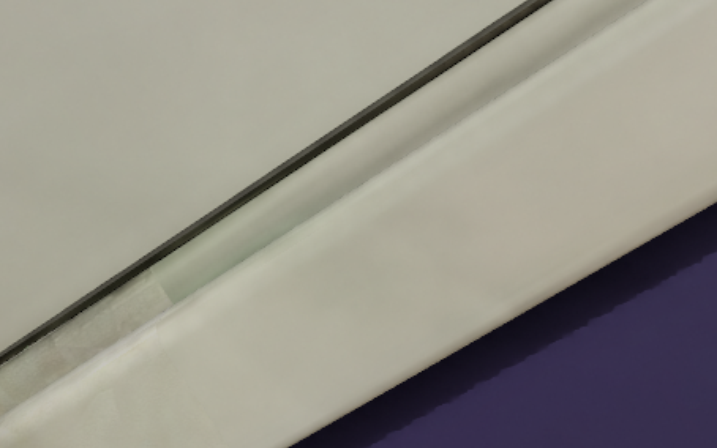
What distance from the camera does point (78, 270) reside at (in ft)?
0.575

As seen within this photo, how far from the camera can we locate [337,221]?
15.3 cm

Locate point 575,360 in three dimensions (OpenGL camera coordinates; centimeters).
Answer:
(4.7, -3.0, -17.2)

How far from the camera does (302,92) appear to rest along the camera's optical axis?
0.168 meters

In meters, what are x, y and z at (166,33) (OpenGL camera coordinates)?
(-0.042, 0.041, -0.169)

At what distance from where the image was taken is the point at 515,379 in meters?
0.173

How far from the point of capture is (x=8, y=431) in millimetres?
160

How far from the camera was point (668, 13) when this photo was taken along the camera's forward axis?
0.480 feet

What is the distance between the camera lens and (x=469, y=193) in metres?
0.150

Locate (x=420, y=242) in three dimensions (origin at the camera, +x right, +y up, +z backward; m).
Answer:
(0.011, -0.004, -0.151)

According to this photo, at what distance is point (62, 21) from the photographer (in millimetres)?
170

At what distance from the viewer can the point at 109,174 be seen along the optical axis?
17.3cm
